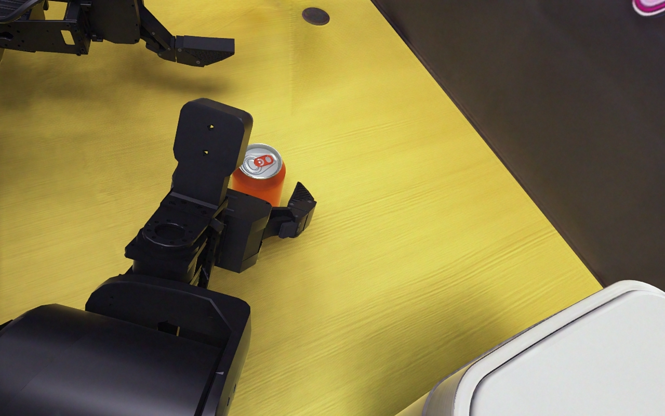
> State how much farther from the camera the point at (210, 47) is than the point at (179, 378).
Roughly 35.2cm.
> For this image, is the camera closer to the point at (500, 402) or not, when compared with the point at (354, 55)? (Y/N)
Y.
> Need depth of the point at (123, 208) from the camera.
Roughly 59.0cm.
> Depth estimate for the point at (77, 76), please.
Roughly 69.5cm.
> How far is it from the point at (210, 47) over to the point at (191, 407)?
Roughly 48.0cm.
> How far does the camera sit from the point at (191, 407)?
Roughly 21.5cm.
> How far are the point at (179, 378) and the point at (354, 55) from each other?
Roughly 75.3cm.
